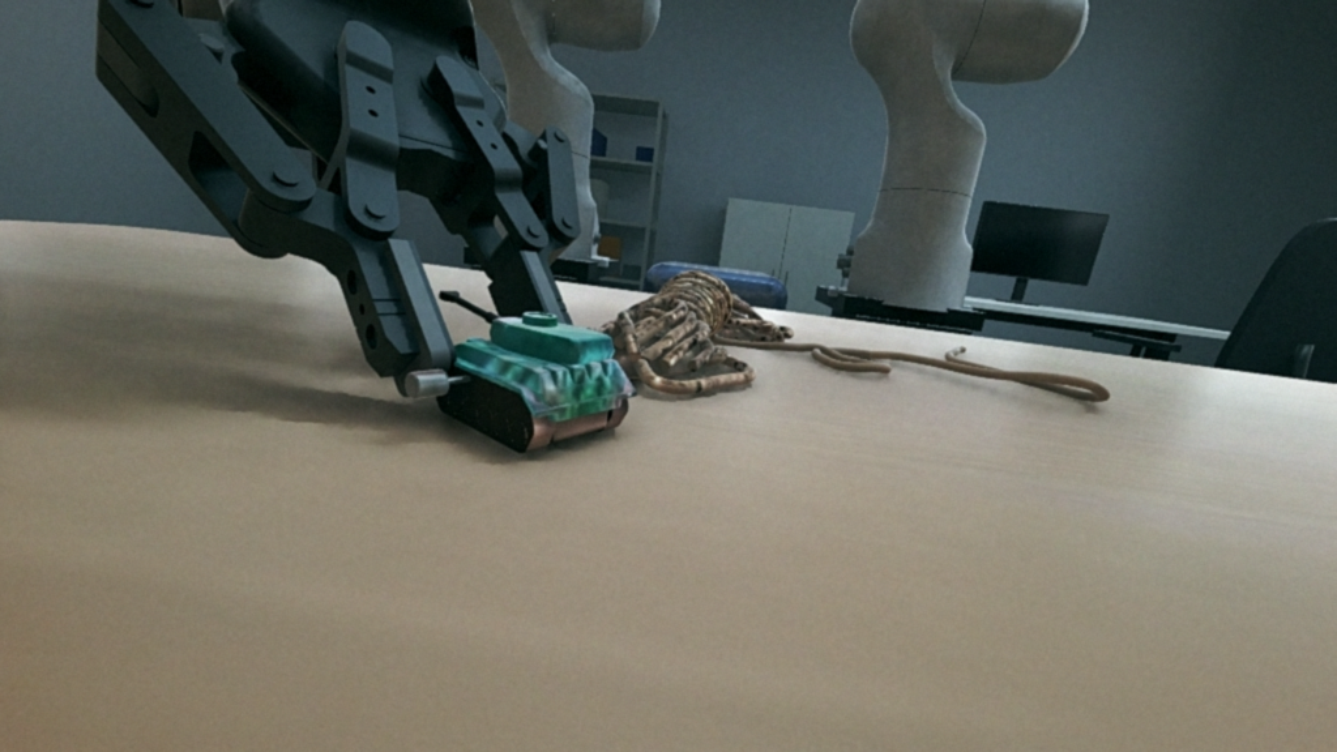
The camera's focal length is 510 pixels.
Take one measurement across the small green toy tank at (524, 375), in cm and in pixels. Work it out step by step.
Physical span ≈ 3.6 cm
Edge pixels: (498, 442), (549, 314)
Span in pixels = √((549 − 498)² + (442 − 314)²) = 138 px
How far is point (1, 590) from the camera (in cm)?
6.4
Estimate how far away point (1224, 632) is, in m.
0.086
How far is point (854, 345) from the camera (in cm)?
36.6
